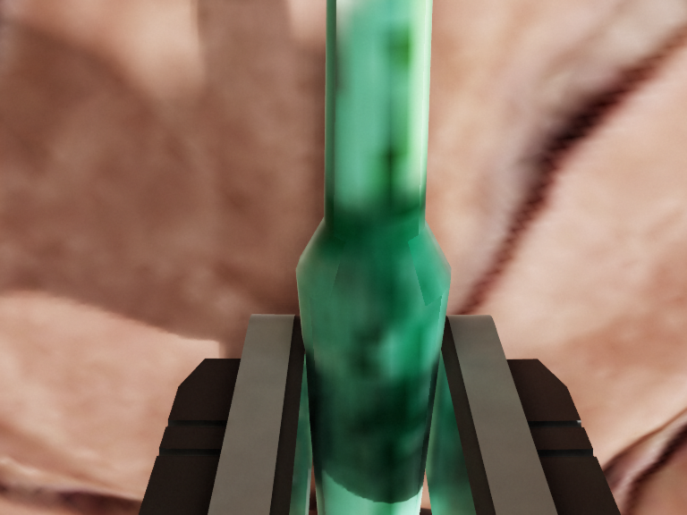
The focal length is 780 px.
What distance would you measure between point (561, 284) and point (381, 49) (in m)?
0.055

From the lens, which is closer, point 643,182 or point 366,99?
point 366,99

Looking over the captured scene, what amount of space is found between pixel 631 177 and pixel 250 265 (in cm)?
5.2

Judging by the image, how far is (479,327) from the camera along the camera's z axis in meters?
0.086

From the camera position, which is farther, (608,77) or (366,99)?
(608,77)

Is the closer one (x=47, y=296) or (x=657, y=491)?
(x=47, y=296)

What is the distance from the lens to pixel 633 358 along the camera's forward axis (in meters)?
0.112

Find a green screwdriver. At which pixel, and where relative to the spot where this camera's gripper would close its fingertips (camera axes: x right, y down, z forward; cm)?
(374, 129), offset (-0.1, -2.9, -2.4)

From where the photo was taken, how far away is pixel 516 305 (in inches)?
4.29

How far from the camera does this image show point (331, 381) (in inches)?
3.15

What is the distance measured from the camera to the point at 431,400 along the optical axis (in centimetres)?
8.6

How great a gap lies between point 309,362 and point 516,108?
0.138ft

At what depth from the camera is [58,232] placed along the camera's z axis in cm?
10.5

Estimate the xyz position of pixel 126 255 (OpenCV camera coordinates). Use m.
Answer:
(-0.030, 0.000, 0.107)

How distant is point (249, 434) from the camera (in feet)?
0.233

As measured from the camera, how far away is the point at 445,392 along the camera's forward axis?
7.9cm

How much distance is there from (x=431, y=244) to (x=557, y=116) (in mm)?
34

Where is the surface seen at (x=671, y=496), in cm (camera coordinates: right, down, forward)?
(5.5, 4.0, 13.0)
